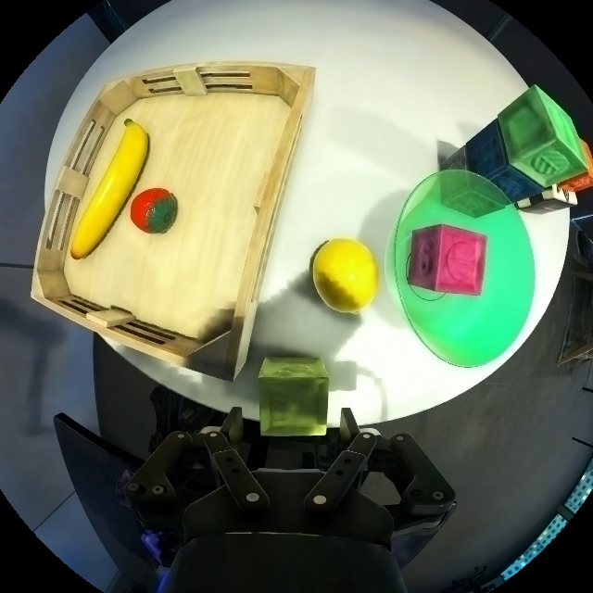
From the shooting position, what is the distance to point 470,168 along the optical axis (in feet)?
0.546

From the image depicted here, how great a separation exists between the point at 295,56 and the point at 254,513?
1.409 ft

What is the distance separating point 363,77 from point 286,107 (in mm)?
123

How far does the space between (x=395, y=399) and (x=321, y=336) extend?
10.9cm

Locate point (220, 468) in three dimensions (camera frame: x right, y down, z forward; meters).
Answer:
(-0.034, 0.077, 0.086)

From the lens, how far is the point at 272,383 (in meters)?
0.174

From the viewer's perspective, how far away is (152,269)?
217 millimetres

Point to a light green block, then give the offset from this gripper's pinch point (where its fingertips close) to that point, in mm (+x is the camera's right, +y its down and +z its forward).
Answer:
[296,404], offset (4, -7, 4)

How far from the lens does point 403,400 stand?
0.229 metres

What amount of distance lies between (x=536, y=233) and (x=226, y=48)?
528 mm

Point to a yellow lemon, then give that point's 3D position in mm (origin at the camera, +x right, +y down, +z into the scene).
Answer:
(345,274), at (35, -16, 172)

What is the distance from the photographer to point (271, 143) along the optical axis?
0.701 ft

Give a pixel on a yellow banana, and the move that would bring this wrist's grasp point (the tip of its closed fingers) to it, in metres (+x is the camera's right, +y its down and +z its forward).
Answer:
(107, 200), offset (-0.193, -0.190, 0.016)

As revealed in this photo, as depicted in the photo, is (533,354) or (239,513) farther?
(533,354)

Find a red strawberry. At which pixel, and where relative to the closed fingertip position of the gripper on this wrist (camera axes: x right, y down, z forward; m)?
[156, 208], offset (-0.120, -0.168, 0.011)

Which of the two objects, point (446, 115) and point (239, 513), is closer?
point (239, 513)

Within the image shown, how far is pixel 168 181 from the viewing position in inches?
8.43

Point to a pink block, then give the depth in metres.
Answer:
[447,260], 0.169 metres

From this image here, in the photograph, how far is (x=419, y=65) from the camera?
0.216 m

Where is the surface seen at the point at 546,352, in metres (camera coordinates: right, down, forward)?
(1.684, 0.378, 0.990)

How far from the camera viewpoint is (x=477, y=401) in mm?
991
